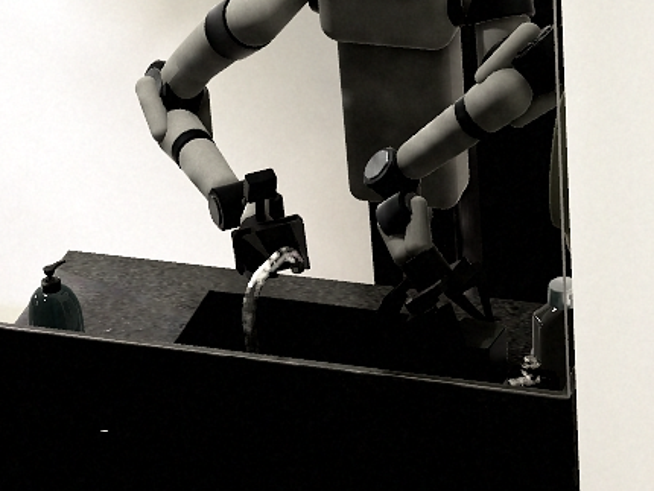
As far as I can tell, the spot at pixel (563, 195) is 4.20 m from the camera.
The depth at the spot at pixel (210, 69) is 4.81 m.
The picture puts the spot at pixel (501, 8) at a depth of 4.64 m.
